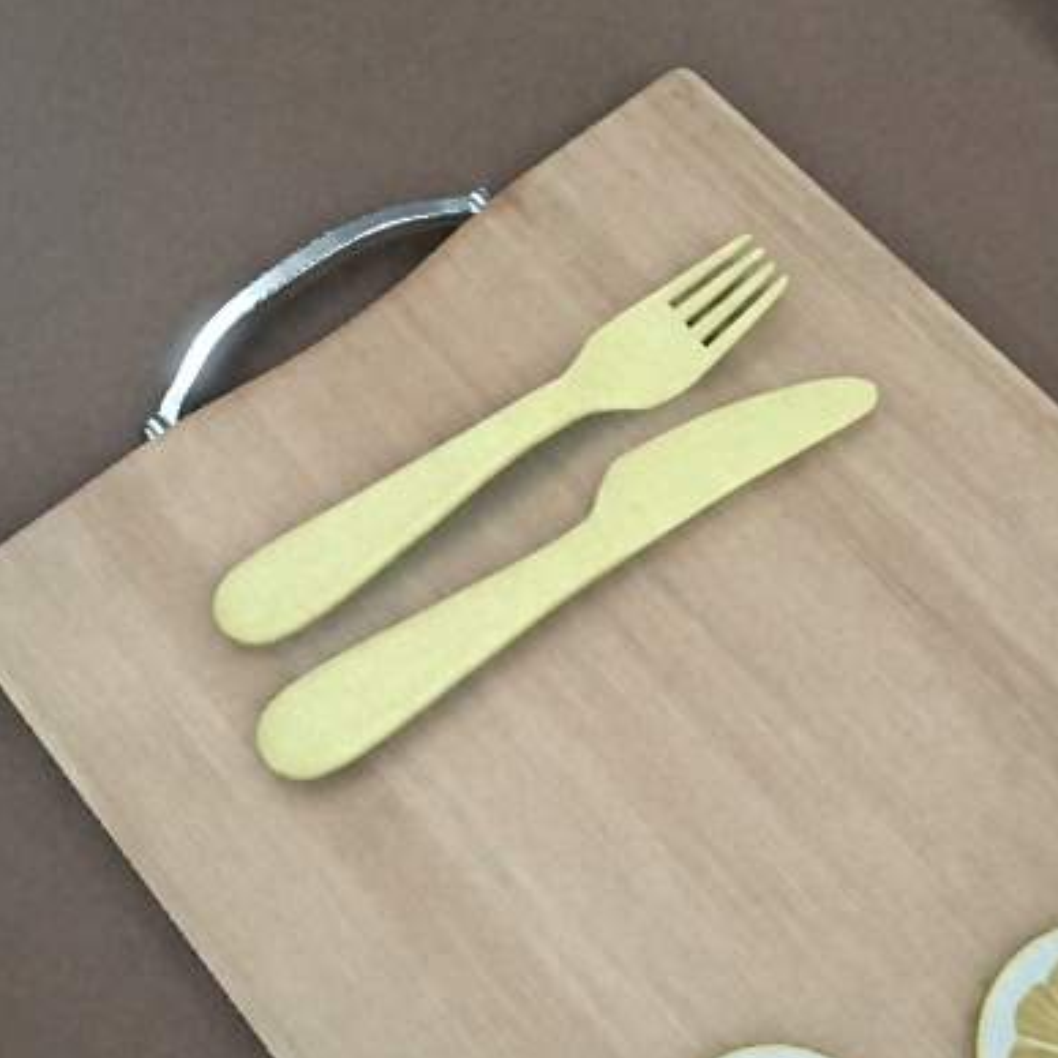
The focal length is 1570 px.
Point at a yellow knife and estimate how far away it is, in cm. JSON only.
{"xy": [312, 726], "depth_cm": 35.0}
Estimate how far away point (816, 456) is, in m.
0.388
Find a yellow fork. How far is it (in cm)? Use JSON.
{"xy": [323, 568], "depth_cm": 36.6}
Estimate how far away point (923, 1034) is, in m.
0.332
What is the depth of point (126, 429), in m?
0.405
